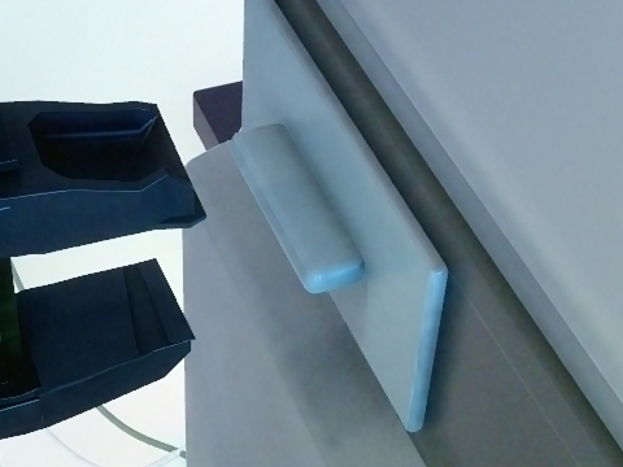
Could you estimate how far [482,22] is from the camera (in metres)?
0.29

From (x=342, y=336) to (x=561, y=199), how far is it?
0.11 metres

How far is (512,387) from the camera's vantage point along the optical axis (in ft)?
0.88

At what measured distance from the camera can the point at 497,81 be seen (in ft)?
0.90

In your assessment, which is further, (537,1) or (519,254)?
(537,1)

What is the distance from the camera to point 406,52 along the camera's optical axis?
281mm

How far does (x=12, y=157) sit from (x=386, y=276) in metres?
0.08

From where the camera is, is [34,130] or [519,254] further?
[34,130]

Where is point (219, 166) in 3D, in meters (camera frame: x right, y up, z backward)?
(-0.025, 0.018, -0.400)

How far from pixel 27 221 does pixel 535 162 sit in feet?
0.31

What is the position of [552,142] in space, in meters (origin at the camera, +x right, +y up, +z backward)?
(0.043, 0.016, -0.263)

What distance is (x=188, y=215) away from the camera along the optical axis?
0.29 m

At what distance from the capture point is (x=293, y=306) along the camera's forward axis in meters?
0.36

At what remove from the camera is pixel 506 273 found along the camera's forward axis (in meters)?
0.27

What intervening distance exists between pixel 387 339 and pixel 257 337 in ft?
0.21

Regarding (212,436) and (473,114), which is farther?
(212,436)

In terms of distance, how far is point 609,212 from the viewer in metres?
0.25
